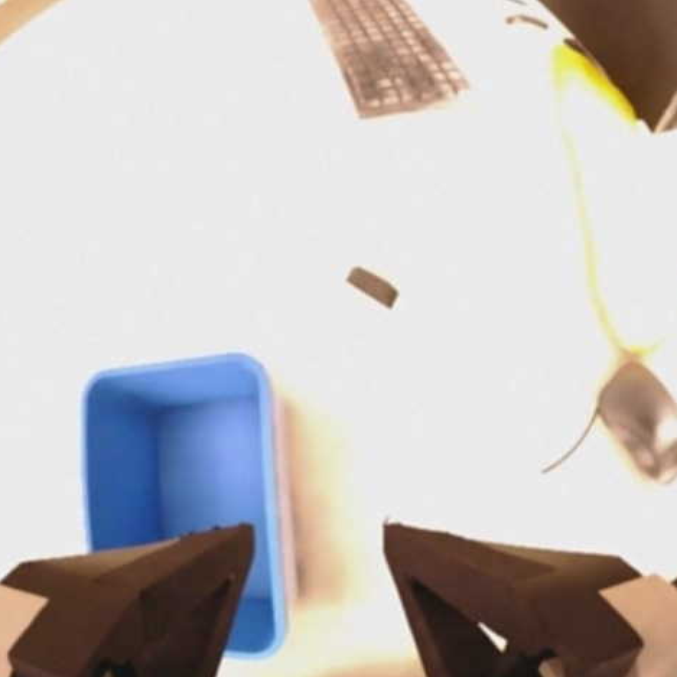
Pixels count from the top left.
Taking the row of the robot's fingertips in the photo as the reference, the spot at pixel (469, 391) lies above it.
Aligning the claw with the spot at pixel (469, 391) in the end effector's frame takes 109 mm to the right and 16 mm up.
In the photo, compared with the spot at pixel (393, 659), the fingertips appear higher.
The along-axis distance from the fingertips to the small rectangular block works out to 174 mm.
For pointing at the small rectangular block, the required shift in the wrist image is up.
